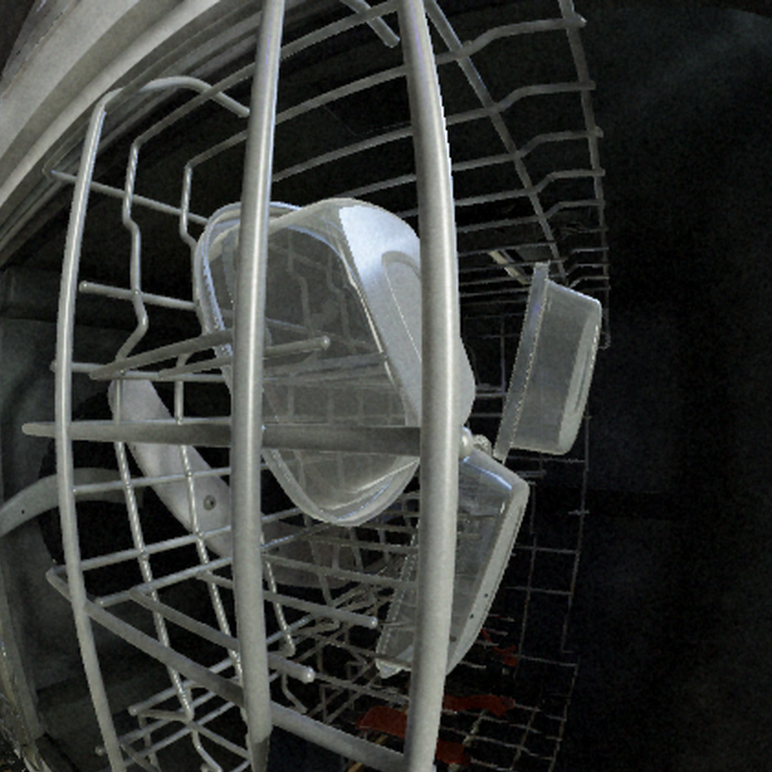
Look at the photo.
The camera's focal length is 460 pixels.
The side-to-side move that centers the gripper on the clear container @ 562,367 is 176 millimetres to the right.
The axial distance from the jaws to the clear container @ 562,367 is 229 millimetres.
